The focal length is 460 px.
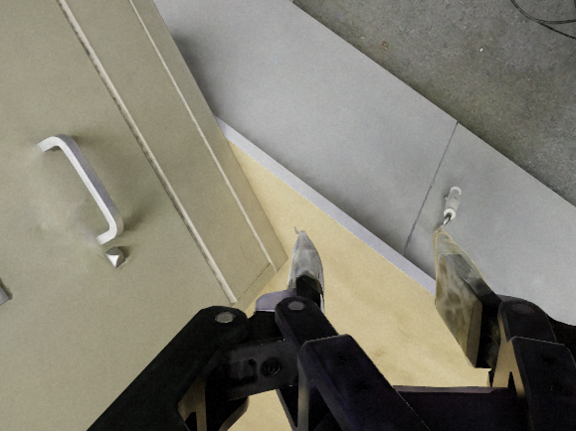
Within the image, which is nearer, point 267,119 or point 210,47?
point 267,119

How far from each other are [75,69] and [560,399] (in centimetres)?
44.5

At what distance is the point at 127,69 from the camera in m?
0.463

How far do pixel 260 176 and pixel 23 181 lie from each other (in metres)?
0.273

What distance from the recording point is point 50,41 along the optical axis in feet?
1.323

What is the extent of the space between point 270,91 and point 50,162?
46.2 cm

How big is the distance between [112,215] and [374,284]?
326 millimetres

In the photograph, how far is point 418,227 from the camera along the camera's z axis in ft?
2.217

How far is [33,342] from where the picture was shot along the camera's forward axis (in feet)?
1.067

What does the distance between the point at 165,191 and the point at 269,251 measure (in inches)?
6.31

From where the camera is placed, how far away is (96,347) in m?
0.361

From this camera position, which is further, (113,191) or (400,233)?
(400,233)

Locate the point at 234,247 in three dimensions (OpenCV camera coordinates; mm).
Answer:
(-61, 36, 519)

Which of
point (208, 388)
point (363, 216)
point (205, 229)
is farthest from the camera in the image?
point (363, 216)

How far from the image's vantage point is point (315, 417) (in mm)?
99

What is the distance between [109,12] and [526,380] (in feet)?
1.642

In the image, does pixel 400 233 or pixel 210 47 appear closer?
pixel 400 233

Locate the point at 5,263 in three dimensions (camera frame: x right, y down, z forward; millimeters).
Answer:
(-197, 34, 325)

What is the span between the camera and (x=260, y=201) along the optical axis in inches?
22.91

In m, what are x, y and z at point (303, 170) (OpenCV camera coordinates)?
(0.023, -0.064, 0.642)

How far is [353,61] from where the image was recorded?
1128mm

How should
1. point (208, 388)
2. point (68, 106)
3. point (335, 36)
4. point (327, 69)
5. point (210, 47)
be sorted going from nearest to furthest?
point (208, 388) < point (68, 106) < point (210, 47) < point (327, 69) < point (335, 36)

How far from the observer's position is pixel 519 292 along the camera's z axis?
2.257 feet
